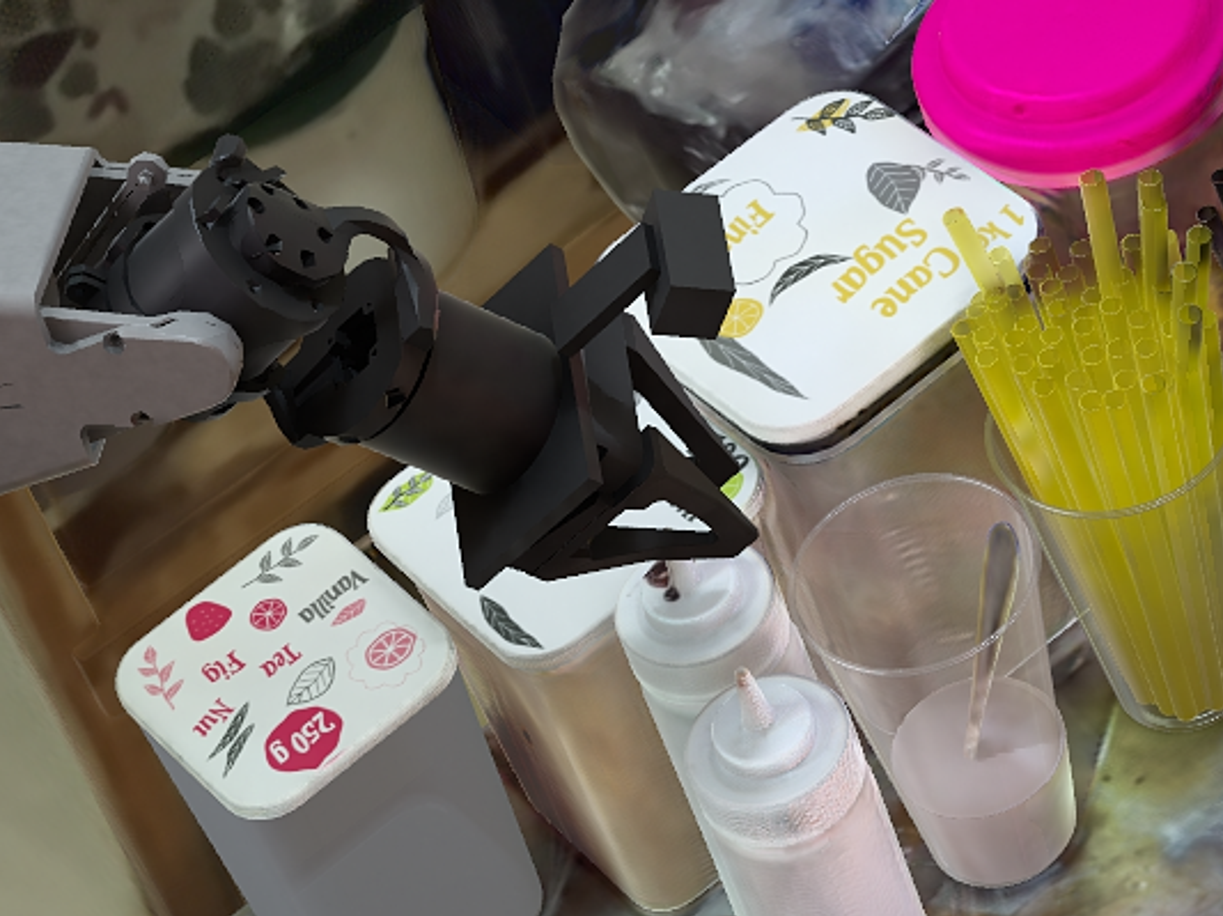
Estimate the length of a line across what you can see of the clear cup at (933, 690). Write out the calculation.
Real size ≈ 7.8 cm
Edges: (865, 732), (1043, 625)
Size in pixels = √((1043 - 865)² + (732 - 625)²) = 208 px
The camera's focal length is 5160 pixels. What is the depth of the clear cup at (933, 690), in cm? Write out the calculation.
Distance from the camera = focal length × real size / size in pixels = 5160 × 7.8 / 208 = 193.5 cm
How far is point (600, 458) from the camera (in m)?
1.691
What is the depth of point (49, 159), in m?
1.665
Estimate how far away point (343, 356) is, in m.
1.695
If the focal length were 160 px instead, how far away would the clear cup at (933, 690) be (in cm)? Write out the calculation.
Distance from the camera = focal length × real size / size in pixels = 160 × 7.8 / 208 = 6.0 cm
